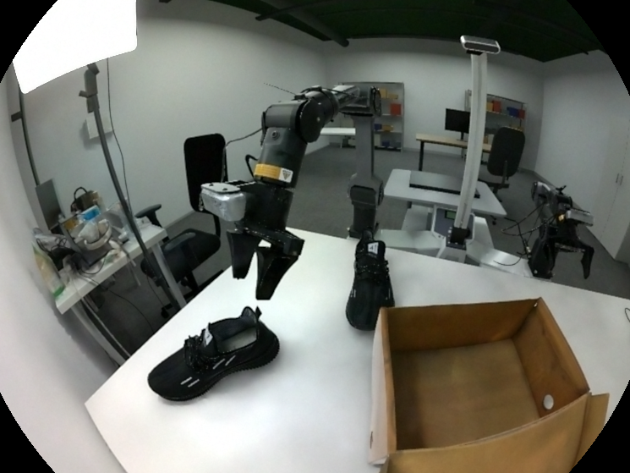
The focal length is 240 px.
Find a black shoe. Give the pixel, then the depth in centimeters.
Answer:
[370, 263], 49.2 centimeters

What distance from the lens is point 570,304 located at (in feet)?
1.24

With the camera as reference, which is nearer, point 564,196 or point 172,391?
point 172,391

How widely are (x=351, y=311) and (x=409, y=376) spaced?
0.17m

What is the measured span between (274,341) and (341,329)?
136mm

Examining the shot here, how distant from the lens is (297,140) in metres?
0.28

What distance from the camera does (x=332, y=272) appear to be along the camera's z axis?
60.8cm

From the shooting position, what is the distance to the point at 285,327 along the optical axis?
463 mm

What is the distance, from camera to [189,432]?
258 mm

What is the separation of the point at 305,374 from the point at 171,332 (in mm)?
316

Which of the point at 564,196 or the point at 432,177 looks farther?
the point at 432,177

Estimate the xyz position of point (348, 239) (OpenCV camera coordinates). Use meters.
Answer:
(0.105, 0.008, 0.742)

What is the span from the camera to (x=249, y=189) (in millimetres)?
257

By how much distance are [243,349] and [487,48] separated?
0.76 metres

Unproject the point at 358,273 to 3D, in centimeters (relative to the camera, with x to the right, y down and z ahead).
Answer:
(9.0, 7.7, 49.0)

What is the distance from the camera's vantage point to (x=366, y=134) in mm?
539

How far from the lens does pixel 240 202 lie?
22.0 cm

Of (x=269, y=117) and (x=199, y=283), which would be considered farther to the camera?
(x=199, y=283)
